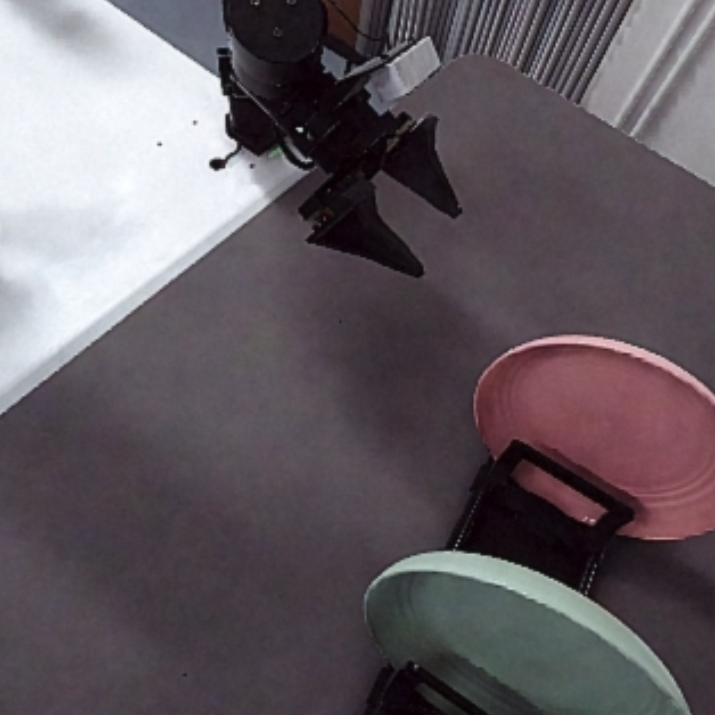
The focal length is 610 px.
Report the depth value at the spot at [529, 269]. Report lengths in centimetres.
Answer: 65.8 centimeters
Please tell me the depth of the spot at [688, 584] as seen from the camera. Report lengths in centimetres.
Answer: 53.5 centimeters
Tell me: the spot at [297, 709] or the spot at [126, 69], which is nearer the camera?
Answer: the spot at [297, 709]
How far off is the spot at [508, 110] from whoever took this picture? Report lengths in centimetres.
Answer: 77.0 centimeters
